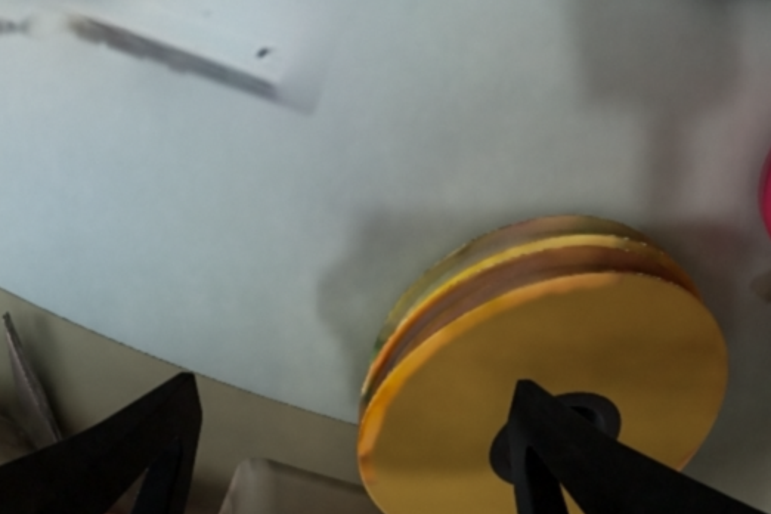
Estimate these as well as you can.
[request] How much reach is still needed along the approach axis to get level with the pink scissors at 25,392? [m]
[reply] 0.043 m
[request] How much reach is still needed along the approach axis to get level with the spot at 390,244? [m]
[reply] 0.054 m
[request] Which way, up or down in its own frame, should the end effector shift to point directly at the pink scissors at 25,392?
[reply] Down
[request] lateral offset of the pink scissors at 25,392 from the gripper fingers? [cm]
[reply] 12.7 cm left
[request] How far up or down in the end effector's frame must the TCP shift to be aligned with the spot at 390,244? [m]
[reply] 0.011 m up
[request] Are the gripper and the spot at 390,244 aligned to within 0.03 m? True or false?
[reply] True
